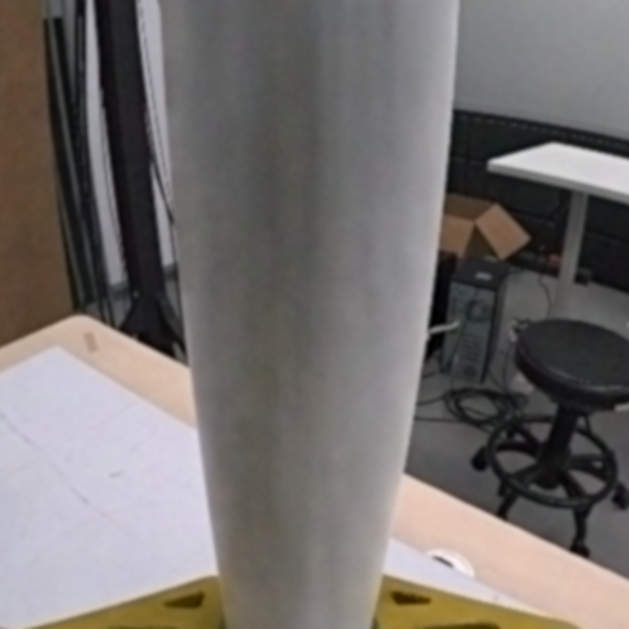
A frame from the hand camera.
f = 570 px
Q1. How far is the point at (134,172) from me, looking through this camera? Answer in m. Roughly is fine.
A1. About 1.47 metres.

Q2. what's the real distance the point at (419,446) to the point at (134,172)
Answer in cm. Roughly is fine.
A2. About 109 centimetres.

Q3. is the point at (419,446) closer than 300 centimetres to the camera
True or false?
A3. True.

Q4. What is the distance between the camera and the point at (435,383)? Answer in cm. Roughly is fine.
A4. About 183 centimetres.

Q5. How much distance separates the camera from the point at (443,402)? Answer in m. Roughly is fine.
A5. About 1.73 metres.

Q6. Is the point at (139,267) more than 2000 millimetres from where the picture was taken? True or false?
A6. False.

